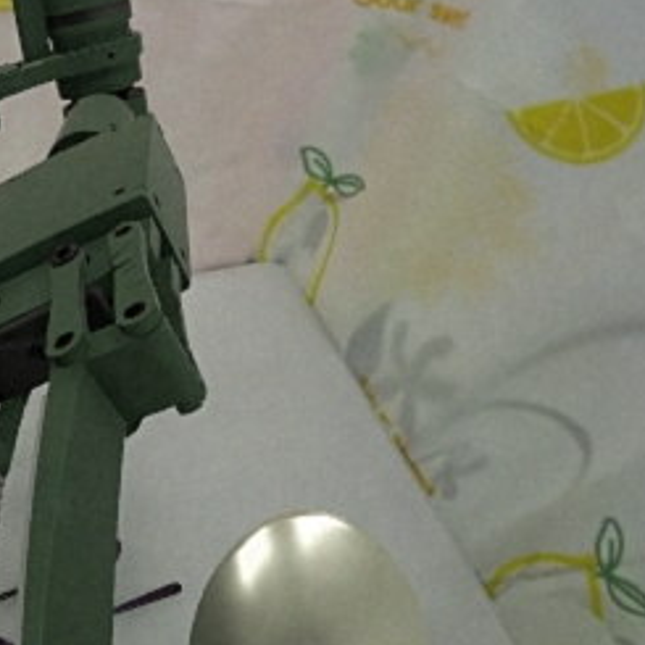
### How far is the spot at <356, 530> from where the picture was taken?
84 millimetres.

### In this image, is the silver spoon at <351, 633> over 100 millimetres away from the camera? Answer yes or no.
No.

### What's the distance to the spot at <61, 635> from the camera position?
91 millimetres.

### Quick check: how far is the silver spoon at <351, 633> from the spot at <85, 596>?
58 millimetres.

### Give me the depth of the spot at <346, 538>.
83 millimetres.

### How far into the scene is the spot at <146, 290>, counting from the camera?
146 millimetres.

